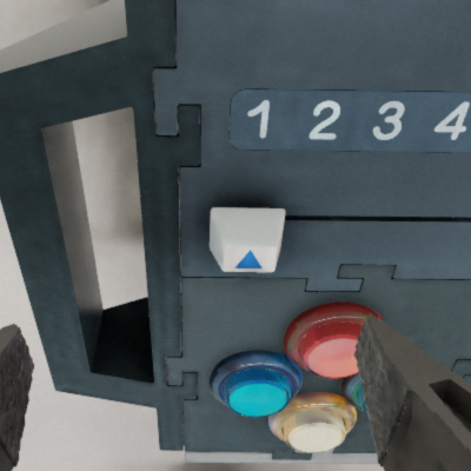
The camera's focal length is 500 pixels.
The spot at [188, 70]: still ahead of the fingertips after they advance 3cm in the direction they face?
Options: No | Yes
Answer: Yes
